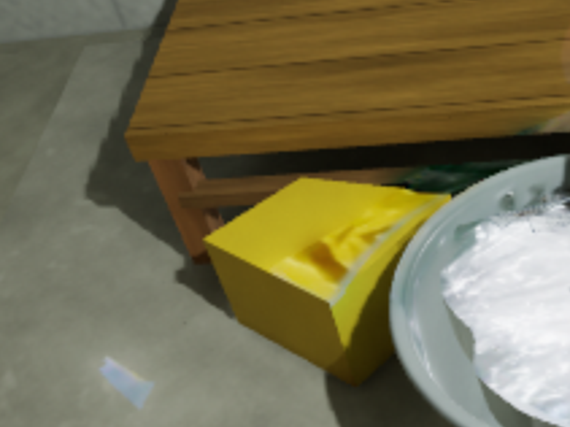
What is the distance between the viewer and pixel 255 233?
1.633 meters

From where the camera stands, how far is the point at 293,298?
1.570 m

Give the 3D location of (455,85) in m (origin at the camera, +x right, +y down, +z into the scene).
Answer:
(0.271, -0.204, 1.600)

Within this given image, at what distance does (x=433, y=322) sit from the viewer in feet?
4.822

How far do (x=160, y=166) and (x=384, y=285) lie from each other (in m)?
0.455

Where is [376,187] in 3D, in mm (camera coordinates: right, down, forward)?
(150, -42, 1640)

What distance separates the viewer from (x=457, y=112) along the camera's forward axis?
155.5cm

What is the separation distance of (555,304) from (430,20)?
0.611 meters

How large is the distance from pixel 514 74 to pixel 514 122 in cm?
8.6

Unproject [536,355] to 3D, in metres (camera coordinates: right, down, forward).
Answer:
(0.325, 0.183, 1.298)

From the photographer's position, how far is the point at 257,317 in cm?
172.3

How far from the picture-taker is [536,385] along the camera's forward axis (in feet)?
4.144

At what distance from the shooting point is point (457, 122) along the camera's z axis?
1571mm

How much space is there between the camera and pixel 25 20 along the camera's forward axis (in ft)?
8.558

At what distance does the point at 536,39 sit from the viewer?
5.359 ft
